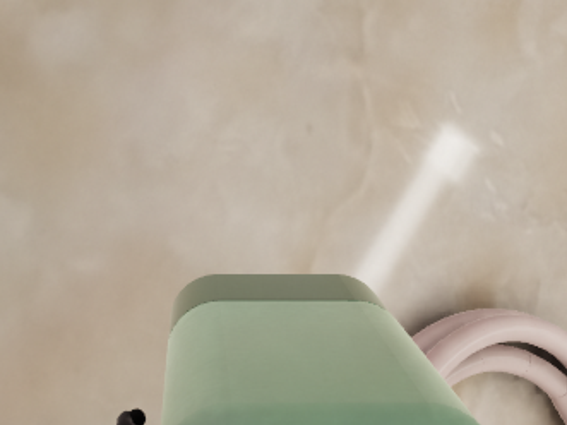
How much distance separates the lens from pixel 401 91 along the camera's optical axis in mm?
235

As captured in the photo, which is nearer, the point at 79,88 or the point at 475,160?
the point at 79,88

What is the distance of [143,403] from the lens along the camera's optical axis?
0.649ft

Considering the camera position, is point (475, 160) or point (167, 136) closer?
point (167, 136)

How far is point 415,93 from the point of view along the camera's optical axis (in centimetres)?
23.7

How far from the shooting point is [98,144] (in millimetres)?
195

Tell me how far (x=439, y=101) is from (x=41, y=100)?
0.368 feet

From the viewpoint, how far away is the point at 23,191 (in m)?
0.186

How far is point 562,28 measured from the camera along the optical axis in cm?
26.3

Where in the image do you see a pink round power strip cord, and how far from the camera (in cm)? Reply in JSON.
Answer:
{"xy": [451, 338], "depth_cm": 22.2}

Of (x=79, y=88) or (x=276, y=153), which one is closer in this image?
(x=79, y=88)

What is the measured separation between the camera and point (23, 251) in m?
0.186

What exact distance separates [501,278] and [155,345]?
0.345ft

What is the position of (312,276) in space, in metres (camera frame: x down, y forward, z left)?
(0.008, 0.105, -0.003)

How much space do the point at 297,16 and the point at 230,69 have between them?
0.081ft

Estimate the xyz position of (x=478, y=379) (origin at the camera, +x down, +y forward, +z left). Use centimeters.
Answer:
(4.7, 24.4, -5.4)

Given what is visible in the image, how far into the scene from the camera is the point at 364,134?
0.751 feet

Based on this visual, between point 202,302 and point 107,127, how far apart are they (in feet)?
0.366
